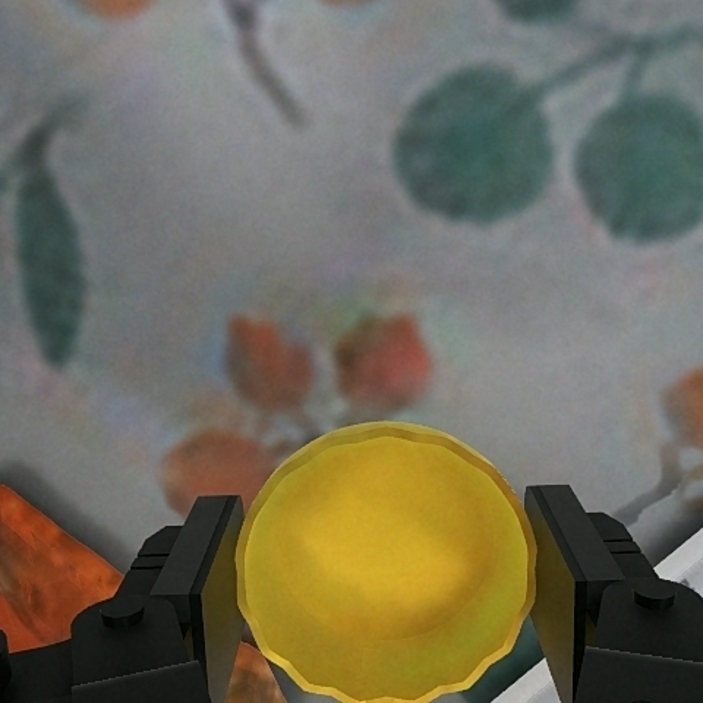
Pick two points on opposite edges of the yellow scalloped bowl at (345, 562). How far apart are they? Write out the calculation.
Actual size ≈ 4.8 cm
Endpoints: (235, 562), (536, 562)
Size in pixels = 536 - 235 = 301 px
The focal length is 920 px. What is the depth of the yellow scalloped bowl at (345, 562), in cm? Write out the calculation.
Distance = focal length × actual size / size in pixels = 920 × 4.8 / 301 = 14.7 cm
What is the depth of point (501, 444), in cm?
22.4
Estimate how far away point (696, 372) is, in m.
0.220
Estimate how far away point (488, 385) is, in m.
0.221
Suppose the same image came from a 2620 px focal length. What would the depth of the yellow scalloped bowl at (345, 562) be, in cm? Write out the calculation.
Distance = focal length × actual size / size in pixels = 2620 × 4.8 / 301 = 41.8 cm
